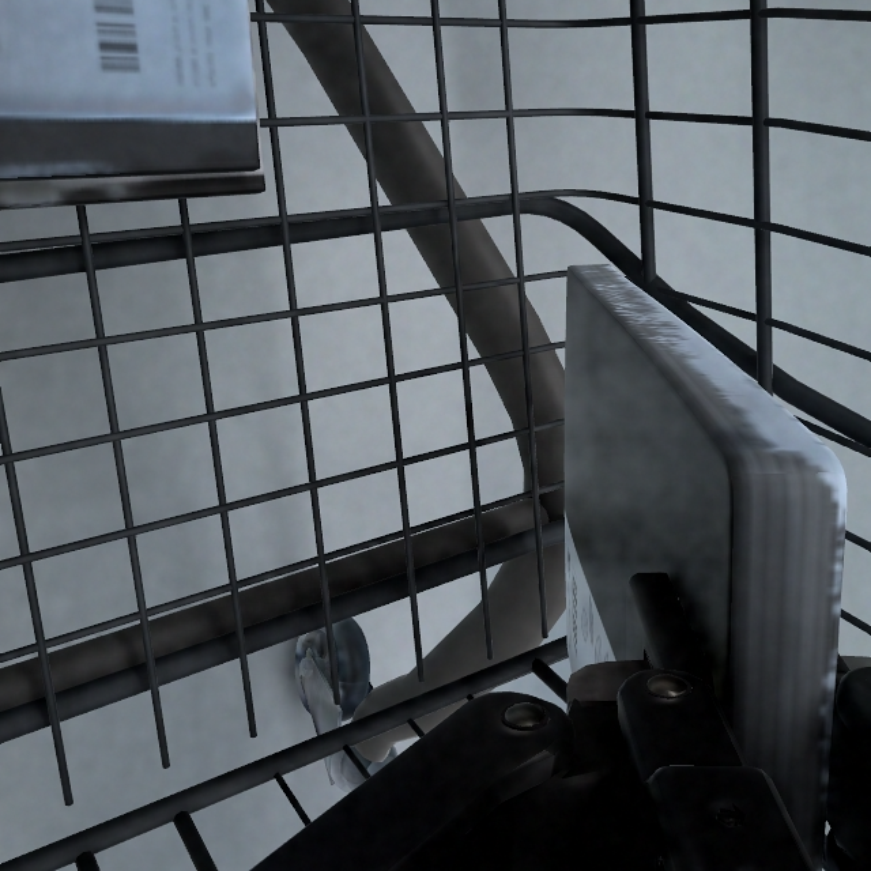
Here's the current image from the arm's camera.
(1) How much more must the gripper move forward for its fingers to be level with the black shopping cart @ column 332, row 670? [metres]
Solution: about 0.137m
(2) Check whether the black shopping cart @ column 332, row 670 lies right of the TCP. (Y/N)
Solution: N
